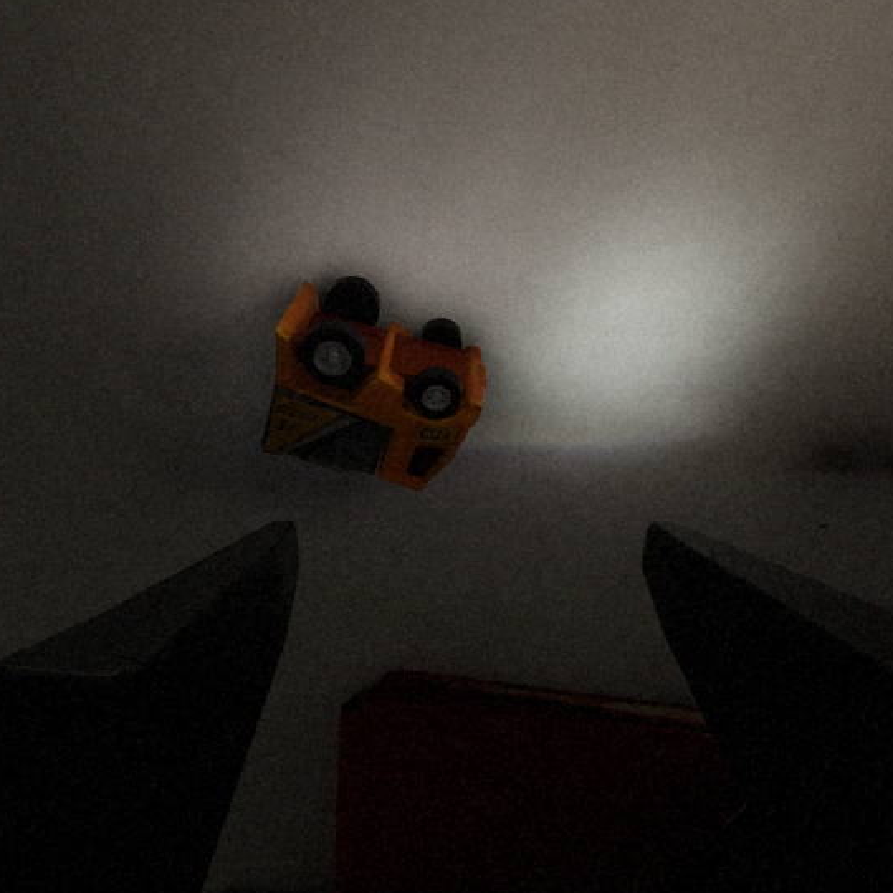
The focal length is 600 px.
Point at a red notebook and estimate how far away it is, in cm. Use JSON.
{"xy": [432, 781], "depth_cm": 23.5}
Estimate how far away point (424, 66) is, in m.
0.110
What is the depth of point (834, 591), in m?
0.078
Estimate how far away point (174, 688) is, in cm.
6.6
